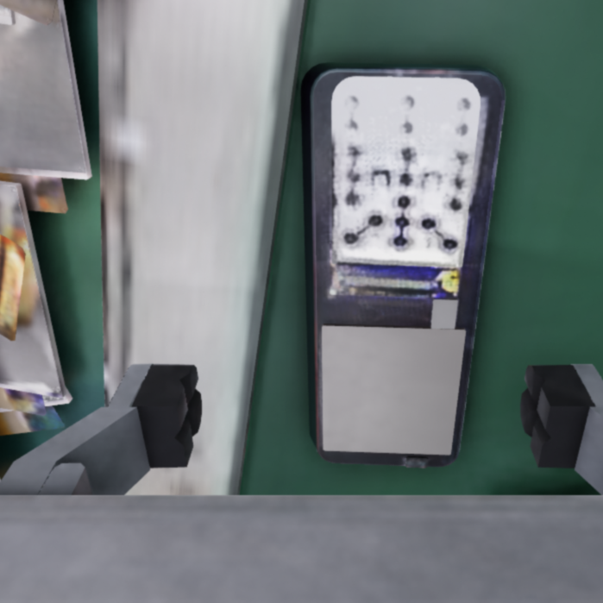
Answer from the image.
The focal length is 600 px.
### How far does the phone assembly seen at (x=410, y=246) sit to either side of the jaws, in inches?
right: 0.5

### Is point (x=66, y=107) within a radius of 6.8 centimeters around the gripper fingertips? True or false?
false

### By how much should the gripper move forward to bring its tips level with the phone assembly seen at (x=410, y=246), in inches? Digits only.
1.2

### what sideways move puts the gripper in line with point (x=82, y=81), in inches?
left: 2.8

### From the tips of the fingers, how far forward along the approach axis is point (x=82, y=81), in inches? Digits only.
1.6

